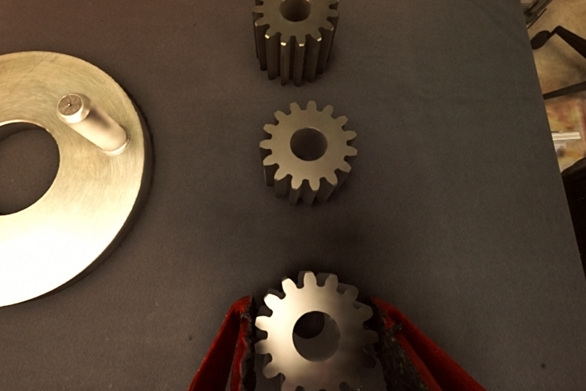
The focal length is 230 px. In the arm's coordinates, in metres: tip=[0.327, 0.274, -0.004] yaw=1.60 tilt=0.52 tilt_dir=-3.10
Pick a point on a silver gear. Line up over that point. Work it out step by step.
Silver gear: pixel (282, 139)
Going straight down, the gripper lands at: (304, 305)
Offset right in the image ~ -0.011 m
Offset up in the image ~ 0.071 m
Image right, in the arm's axes = (cos(yaw), sin(yaw)) = (cos(1.60), sin(1.60)) = (-0.029, 1.000)
Image up, in the arm's axes = (-sin(yaw), cos(yaw)) = (-1.000, -0.029)
Move = offset right * image right + offset up * image up = -0.011 * (-0.029, 1.000) + 0.071 * (-1.000, -0.029) = (-0.071, -0.013) m
Target = tip + move = (0.327, 0.274) + (-0.071, -0.013) = (0.256, 0.261) m
Length of the move = sqrt((-0.071)**2 + (-0.013)**2) = 0.072 m
Lined up already (within 0.02 m)? 0.072 >= 0.02, so no
